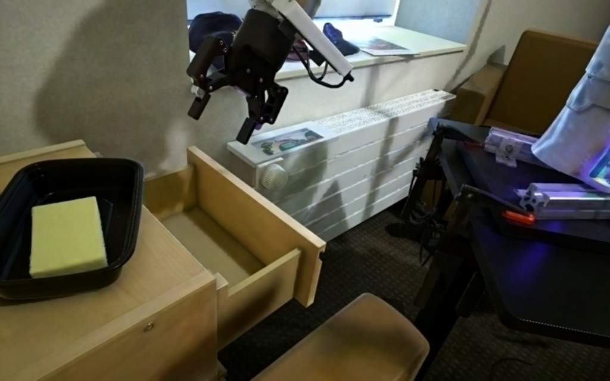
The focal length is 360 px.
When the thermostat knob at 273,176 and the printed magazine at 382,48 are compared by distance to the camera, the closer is the thermostat knob.
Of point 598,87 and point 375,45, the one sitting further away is point 375,45.
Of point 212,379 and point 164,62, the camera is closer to point 212,379.
